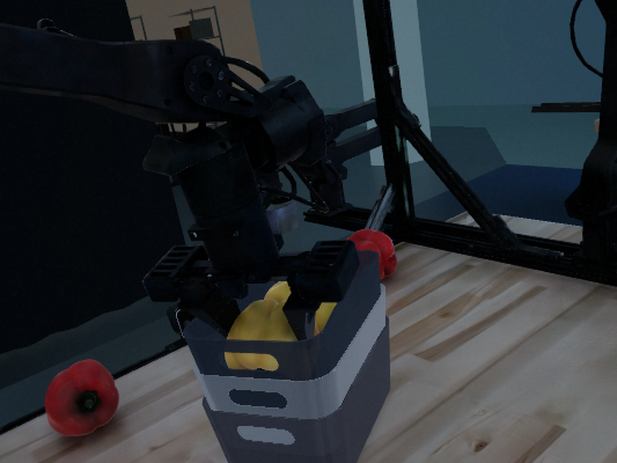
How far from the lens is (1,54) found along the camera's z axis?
357 millimetres

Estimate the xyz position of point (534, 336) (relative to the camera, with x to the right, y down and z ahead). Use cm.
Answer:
(27.0, 12.5, 72.8)

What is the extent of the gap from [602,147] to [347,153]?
600 millimetres

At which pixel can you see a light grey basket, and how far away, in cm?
[314, 401], 50.8 cm

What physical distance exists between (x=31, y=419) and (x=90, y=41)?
54.3 cm

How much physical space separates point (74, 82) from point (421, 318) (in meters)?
0.565

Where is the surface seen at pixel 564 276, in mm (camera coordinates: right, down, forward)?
(363, 63, 864)

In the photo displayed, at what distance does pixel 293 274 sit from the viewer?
1.669ft

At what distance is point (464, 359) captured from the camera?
2.322 feet

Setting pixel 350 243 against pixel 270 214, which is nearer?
pixel 350 243

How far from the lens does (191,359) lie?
829mm

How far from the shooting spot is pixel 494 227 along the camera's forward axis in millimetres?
940

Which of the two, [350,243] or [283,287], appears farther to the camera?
[283,287]

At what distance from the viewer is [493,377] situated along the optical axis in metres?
0.663

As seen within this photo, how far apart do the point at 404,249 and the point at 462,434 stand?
0.515 metres

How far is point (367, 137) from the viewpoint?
1.320 meters

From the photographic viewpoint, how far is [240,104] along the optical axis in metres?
0.448

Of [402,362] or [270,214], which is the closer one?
[270,214]
